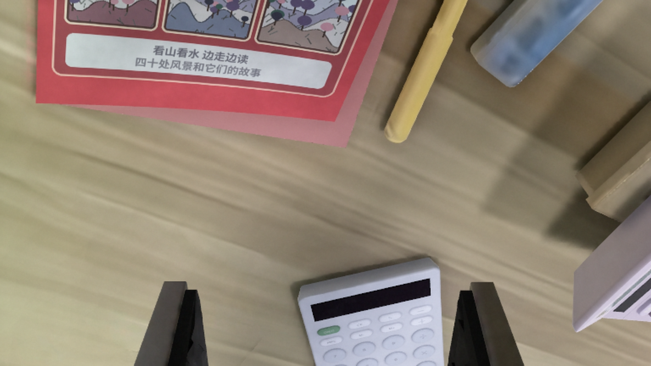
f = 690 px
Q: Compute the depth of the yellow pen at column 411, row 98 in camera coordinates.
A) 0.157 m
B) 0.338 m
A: B) 0.338 m
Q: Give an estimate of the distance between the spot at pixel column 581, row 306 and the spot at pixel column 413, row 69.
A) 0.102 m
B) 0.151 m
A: B) 0.151 m
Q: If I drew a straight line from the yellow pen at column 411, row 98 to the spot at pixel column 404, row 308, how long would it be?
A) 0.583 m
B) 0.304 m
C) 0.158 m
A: C) 0.158 m
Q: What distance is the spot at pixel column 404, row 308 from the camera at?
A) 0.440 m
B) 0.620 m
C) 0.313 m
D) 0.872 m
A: A) 0.440 m
